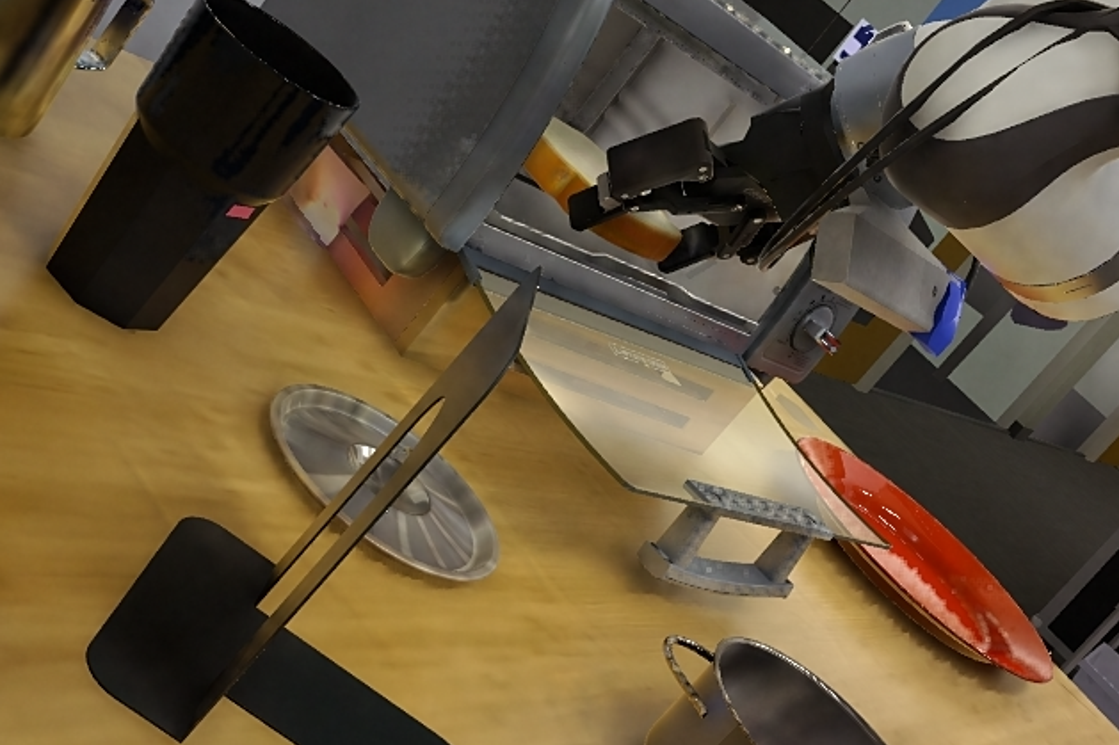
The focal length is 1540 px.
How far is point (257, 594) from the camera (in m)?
0.540
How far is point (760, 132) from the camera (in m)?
0.837
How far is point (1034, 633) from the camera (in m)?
1.213
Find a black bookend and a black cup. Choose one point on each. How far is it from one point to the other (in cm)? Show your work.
Black bookend: pixel (201, 607), depth: about 51.2 cm
Black cup: pixel (246, 130), depth: about 59.2 cm
Difference in the image plane: about 17.0 cm
Depth difference = 59.2 - 51.2 = 8.0 cm
Total distance = sqrt(difference in the image plane^2 + depth difference^2) = sqrt(17.0^2 + 8.0^2) = 18.8 cm
